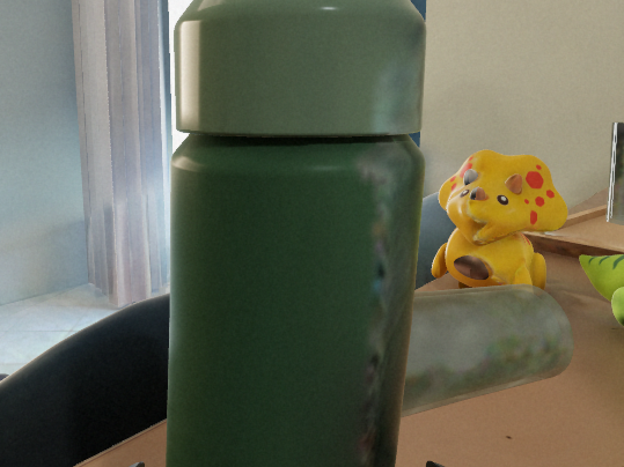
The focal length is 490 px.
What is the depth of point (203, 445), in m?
0.12
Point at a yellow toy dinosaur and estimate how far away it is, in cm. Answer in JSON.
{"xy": [490, 223], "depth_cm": 40.0}
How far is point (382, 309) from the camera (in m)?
0.11
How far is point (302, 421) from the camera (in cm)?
10.9
